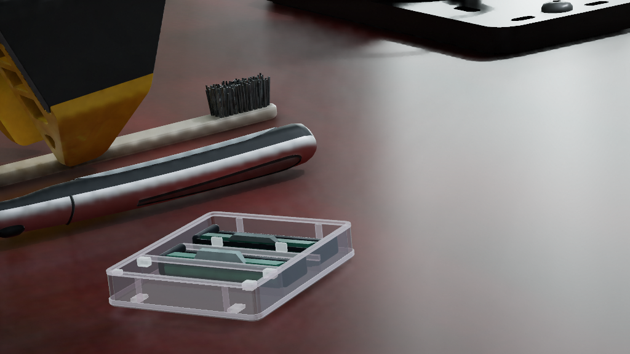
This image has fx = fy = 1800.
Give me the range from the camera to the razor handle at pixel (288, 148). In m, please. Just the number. 0.538
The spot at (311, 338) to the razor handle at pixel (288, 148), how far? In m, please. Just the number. 0.135
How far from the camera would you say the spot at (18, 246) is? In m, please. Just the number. 0.502
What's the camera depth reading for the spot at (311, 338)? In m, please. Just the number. 0.412
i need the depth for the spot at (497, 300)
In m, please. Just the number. 0.425
